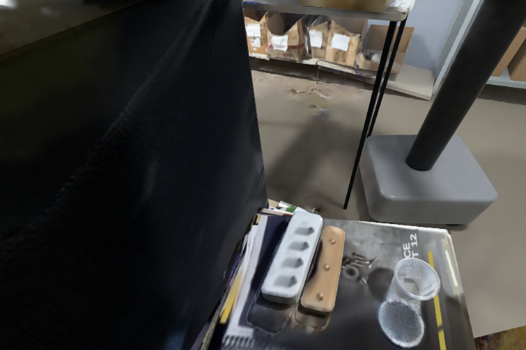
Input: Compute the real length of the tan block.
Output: 0.134 m.
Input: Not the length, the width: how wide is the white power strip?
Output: 0.051 m.
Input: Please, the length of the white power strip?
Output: 0.142 m.
